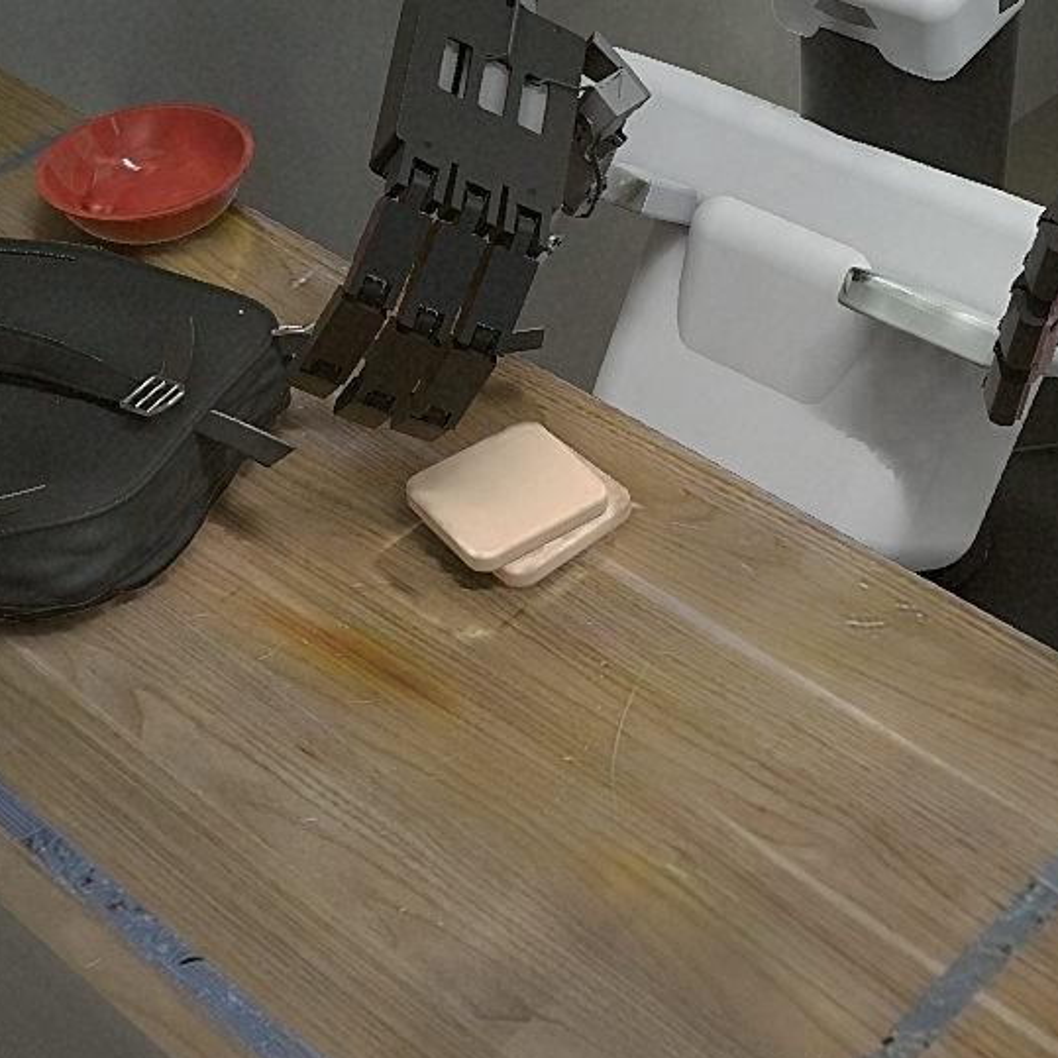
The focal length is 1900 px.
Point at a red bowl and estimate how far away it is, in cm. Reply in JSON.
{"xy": [124, 189], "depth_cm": 149.4}
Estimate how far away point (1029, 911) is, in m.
0.952
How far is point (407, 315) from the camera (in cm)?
106.1
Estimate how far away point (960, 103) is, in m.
1.426
